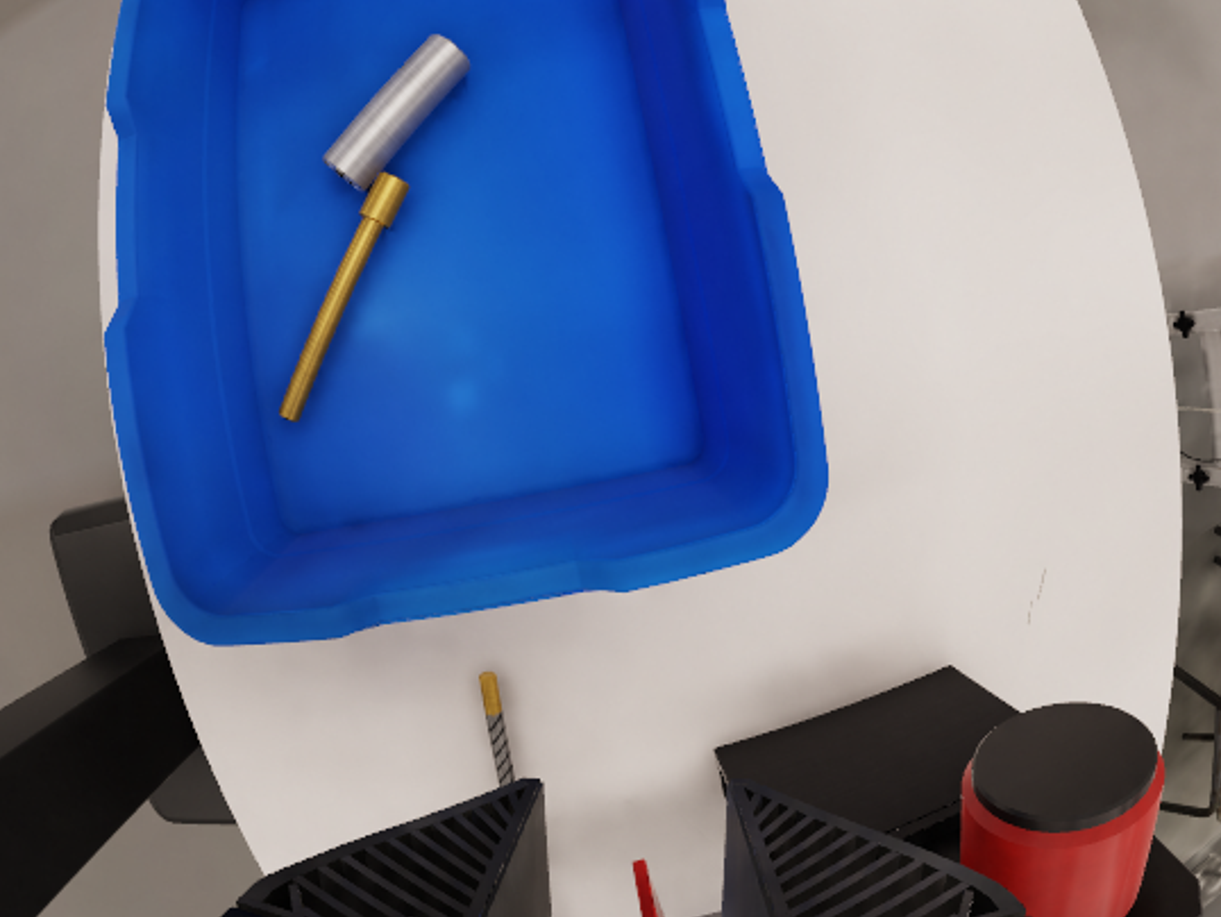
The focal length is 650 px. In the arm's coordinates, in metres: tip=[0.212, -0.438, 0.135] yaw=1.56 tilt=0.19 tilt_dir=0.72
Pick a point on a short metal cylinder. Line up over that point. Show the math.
Short metal cylinder: at (445, 62)
Where the gripper would land: (588, 557)
Error right in the image ≈ -0.061 m
Error up in the image ≈ 0.207 m
Image right, in the arm's axes = (cos(yaw), sin(yaw)) = (cos(1.56), sin(1.56)) = (0.011, 1.000)
Image up, in the arm's axes = (-sin(yaw), cos(yaw)) = (-1.000, 0.011)
Move = error right × image right + error up × image up = -0.061 × (0.011, 1.000) + 0.207 × (-1.000, 0.011) = (-0.208, -0.059) m
Goal = tip + move = (0.212, -0.438) + (-0.208, -0.059) = (0.004, -0.497) m
Distance to move = √((-0.208)² + (-0.059)²) = 0.216 m
Lined up already (within 0.02 m)? 0.216 ≥ 0.02, so no
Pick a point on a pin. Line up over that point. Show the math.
Pin: at (316, 348)
Where the gripper would land: (588, 557)
Error right in the image ≈ -0.112 m
Error up in the image ≈ 0.089 m
Image right, in the arm's axes = (cos(yaw), sin(yaw)) = (cos(1.56), sin(1.56)) = (0.011, 1.000)
Image up, in the arm's axes = (-sin(yaw), cos(yaw)) = (-1.000, 0.011)
Move = error right × image right + error up × image up = -0.112 × (0.011, 1.000) + 0.089 × (-1.000, 0.011) = (-0.090, -0.111) m
Goal = tip + move = (0.212, -0.438) + (-0.090, -0.111) = (0.122, -0.549) m
Distance to move = √((-0.090)² + (-0.111)²) = 0.143 m
Lined up already (within 0.02 m)? 0.143 ≥ 0.02, so no
